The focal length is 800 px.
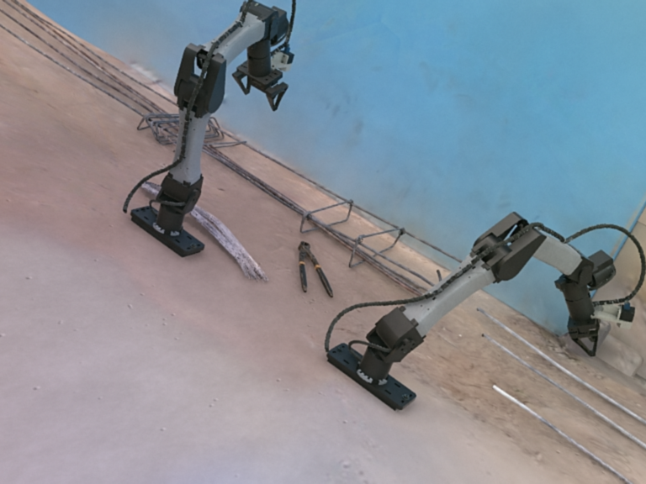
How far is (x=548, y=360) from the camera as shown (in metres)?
1.999

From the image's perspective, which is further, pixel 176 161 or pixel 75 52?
pixel 75 52

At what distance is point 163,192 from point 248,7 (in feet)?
1.556

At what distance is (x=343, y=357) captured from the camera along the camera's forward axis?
169.8cm

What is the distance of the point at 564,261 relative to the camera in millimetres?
1737

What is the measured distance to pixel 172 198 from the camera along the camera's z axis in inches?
75.24

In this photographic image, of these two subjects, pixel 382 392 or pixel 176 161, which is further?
pixel 176 161

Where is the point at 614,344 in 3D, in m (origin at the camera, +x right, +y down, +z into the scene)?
(0.762, 0.267, 2.101)

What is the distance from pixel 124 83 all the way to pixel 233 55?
100.9 cm

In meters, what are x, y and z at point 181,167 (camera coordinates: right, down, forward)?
(-0.325, -0.171, 1.838)

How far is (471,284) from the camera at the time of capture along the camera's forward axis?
64.27 inches

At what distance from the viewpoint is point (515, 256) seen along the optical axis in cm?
161.2

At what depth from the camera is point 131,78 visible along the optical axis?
2.706m

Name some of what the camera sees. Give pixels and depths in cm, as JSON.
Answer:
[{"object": "grey steel rebar cage", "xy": [403, 231], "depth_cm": 225.8}, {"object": "single long rebar", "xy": [566, 391], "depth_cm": 187.2}, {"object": "pliers", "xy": [303, 247], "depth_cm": 208.9}]

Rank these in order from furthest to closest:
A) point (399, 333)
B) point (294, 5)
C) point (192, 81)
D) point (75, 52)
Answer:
point (75, 52)
point (294, 5)
point (192, 81)
point (399, 333)

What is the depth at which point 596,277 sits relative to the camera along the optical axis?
6.037 ft

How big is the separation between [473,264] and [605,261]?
0.396 meters

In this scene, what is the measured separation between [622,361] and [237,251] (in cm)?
103.8
